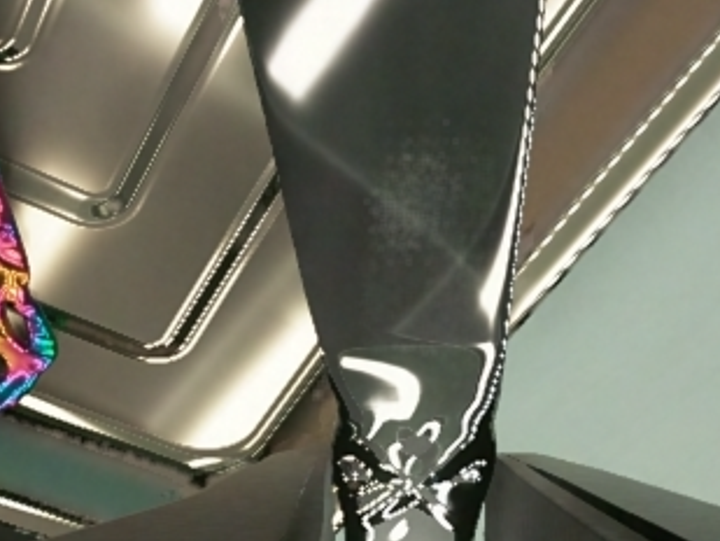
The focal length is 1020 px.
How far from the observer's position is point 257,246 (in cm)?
17.9

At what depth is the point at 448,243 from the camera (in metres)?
0.071

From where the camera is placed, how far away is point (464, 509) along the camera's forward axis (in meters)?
0.085

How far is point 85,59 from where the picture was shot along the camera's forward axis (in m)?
0.157

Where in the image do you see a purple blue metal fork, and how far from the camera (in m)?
(3, 276), 0.177 m

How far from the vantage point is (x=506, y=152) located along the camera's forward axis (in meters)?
0.066

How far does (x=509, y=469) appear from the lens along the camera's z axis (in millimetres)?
76

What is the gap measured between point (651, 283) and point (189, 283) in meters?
0.084

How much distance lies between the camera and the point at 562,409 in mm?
207

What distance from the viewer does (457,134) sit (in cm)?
6.5

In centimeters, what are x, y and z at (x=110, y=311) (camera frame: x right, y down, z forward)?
(-4.6, 0.7, 18.7)

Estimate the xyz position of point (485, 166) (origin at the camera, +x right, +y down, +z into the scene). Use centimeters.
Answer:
(0.8, -0.7, 6.7)

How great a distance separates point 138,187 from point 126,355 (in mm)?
40
